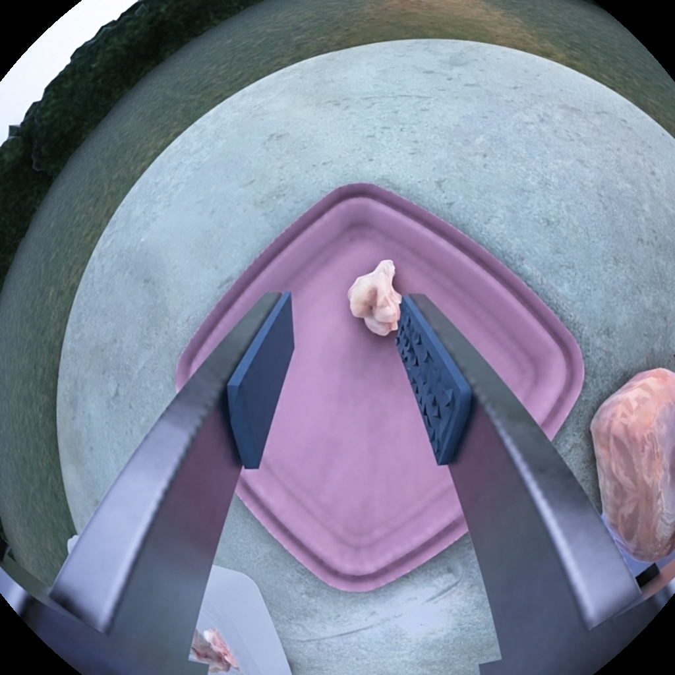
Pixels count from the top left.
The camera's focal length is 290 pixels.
Input: Check whether the distance from the camera to the point at (226, 162) is below 3.6 inches. Answer yes or no.
Output: no
Input: What's the distance to the point at (419, 129) from the camera position?
Output: 6.7 inches
Input: The point at (354, 308) to the point at (312, 507), how far?
Output: 4.0 inches
